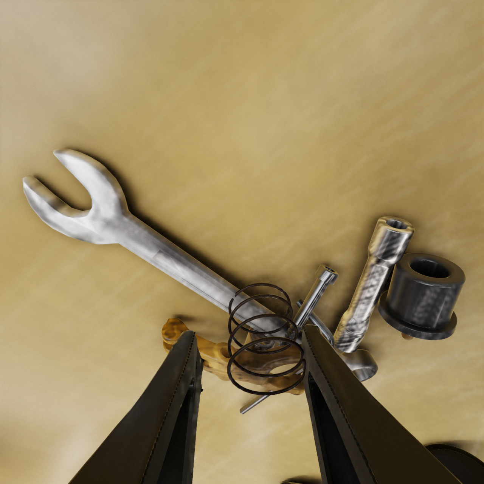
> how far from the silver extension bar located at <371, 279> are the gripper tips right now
Approximately 0.054 meters
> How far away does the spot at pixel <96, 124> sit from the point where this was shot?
Approximately 0.087 meters
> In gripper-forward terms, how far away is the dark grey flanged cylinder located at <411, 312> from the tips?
Approximately 0.008 meters
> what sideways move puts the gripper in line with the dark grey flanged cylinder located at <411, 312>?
Right: 0.061 meters
